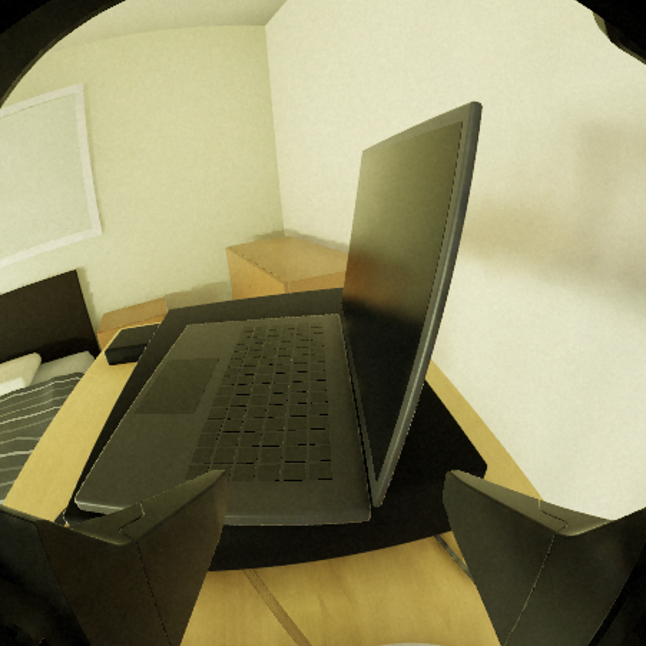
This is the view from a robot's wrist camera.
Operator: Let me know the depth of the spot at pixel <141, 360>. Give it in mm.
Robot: 452 mm.
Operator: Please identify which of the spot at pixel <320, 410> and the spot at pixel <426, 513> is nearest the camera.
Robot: The spot at pixel <426, 513>.
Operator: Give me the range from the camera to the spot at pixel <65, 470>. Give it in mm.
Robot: 362 mm.
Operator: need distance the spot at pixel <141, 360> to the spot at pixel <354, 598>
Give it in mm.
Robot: 397 mm.
